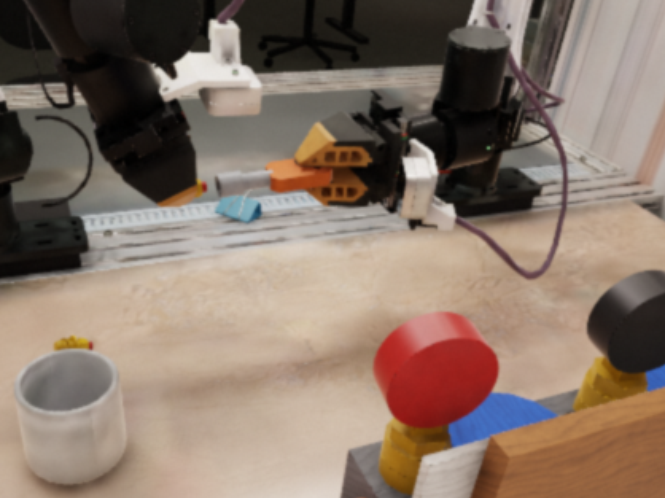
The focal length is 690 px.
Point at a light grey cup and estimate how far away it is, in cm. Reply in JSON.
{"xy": [93, 435], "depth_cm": 49.4}
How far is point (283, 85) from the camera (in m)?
1.338
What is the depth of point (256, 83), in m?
0.529
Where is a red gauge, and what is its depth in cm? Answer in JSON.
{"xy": [441, 369], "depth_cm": 27.4}
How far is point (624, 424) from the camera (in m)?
0.270
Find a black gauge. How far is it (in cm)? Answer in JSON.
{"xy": [654, 326], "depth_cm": 31.7}
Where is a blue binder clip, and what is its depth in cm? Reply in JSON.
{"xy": [245, 213], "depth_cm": 87.1}
